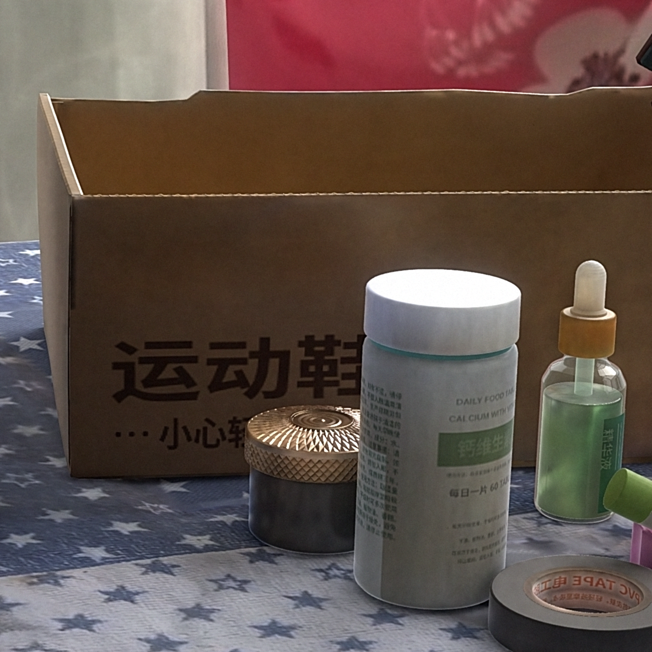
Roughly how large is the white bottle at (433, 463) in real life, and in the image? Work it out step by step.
True size ≈ 8.2 cm
Edge pixels: (426, 609), (439, 360)
Size in pixels = √((439 − 426)² + (609 − 360)²) = 249 px
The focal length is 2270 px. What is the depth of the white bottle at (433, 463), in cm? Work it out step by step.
Distance from the camera = focal length × true size ÷ size in pixels = 2270 × 8.2 ÷ 249 = 74.8 cm
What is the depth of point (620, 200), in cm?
83.6
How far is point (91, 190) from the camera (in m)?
1.009
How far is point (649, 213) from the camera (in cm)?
83.9
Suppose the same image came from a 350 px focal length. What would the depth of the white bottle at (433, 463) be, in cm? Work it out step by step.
Distance from the camera = focal length × true size ÷ size in pixels = 350 × 8.2 ÷ 249 = 11.5 cm
